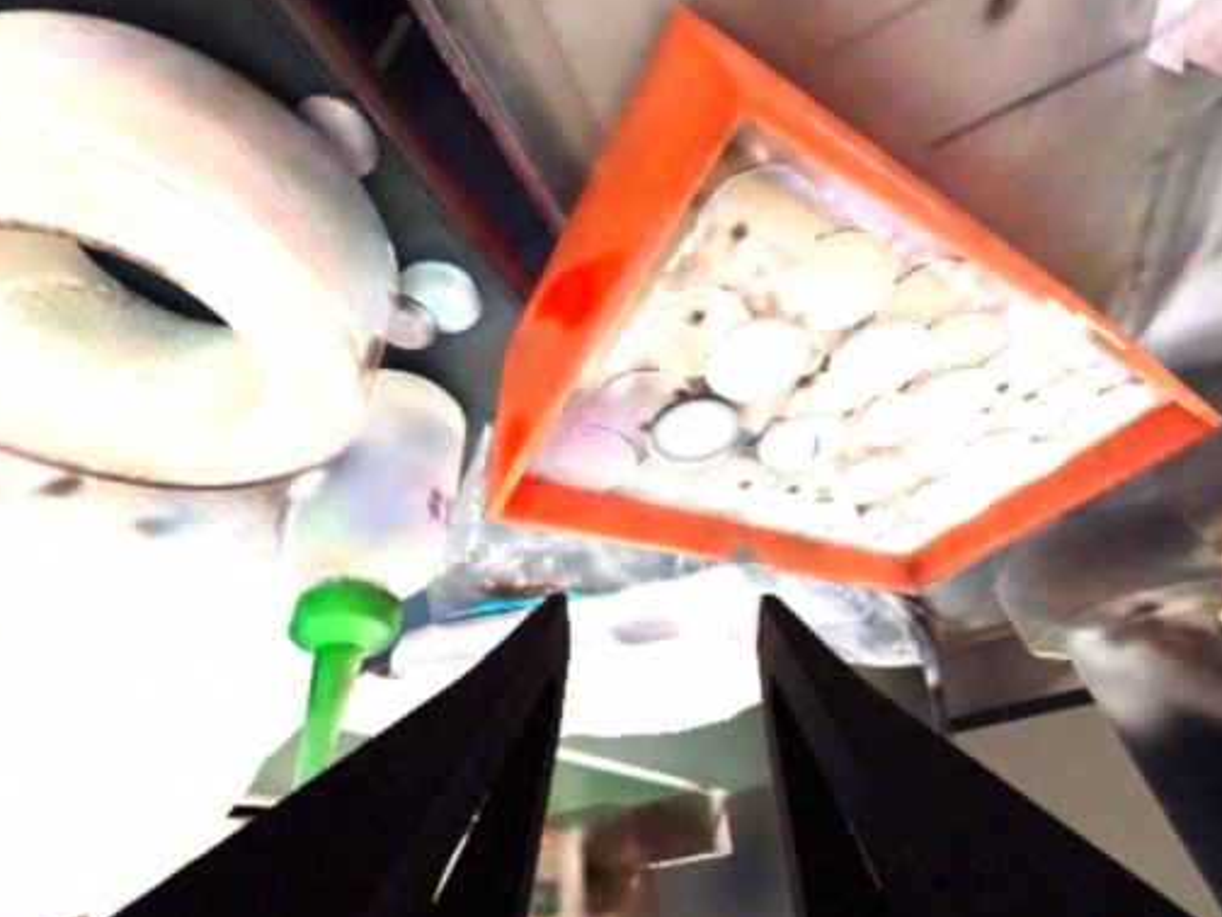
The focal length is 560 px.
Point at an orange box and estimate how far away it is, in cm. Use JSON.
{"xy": [675, 141], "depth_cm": 9.9}
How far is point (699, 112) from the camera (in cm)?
9.2
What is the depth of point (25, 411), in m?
0.161
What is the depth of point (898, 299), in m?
0.131
